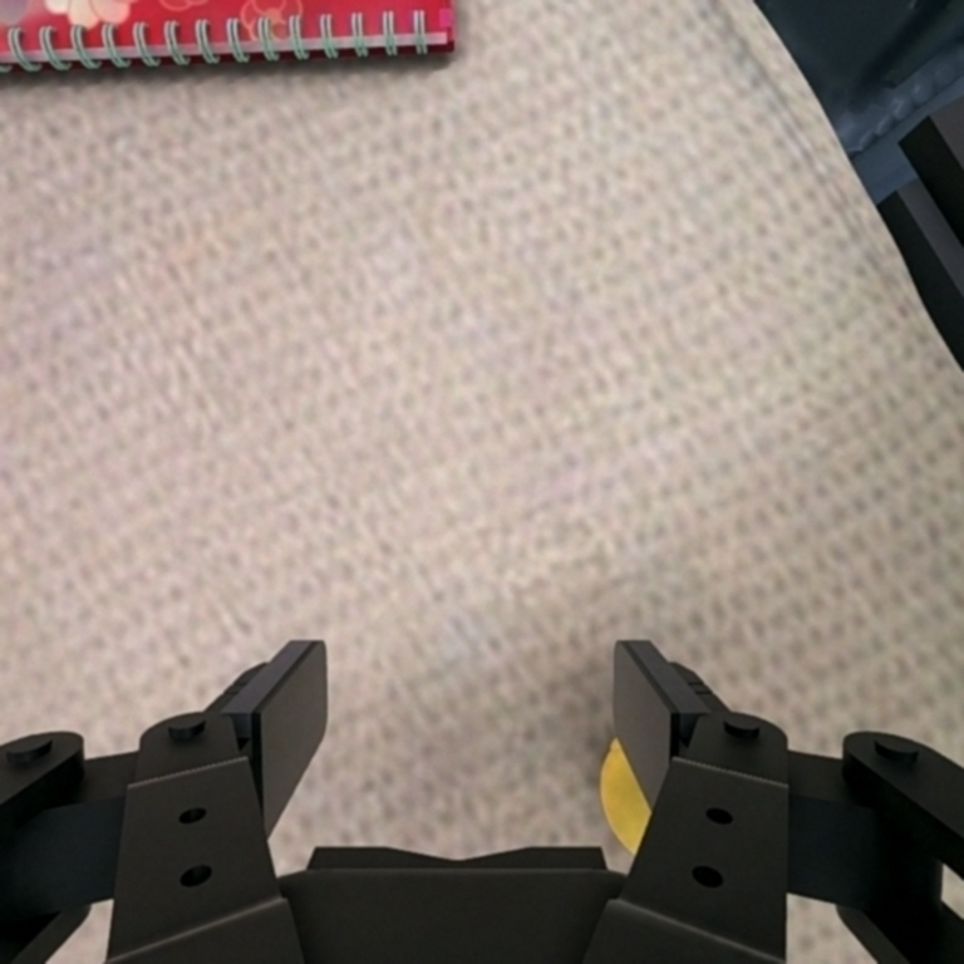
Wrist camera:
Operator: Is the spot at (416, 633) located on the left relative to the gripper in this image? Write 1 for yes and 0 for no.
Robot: 1
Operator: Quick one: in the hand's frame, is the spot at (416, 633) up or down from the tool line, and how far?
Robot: 1.4 centimeters down
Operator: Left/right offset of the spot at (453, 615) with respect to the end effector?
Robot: 0.7 centimeters left
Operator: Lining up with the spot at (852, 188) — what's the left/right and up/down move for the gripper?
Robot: 14.1 centimeters right and 14.7 centimeters up
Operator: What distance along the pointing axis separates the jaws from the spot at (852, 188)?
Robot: about 10.0 centimeters
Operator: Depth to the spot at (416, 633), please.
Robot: about 20.4 centimeters
